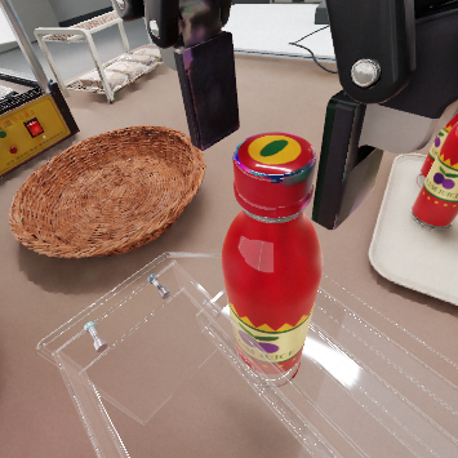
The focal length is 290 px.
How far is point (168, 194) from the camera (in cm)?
46.1
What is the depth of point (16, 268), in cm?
40.9
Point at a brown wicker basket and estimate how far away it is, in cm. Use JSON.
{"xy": [134, 238], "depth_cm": 35.1}
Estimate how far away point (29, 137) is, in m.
0.58
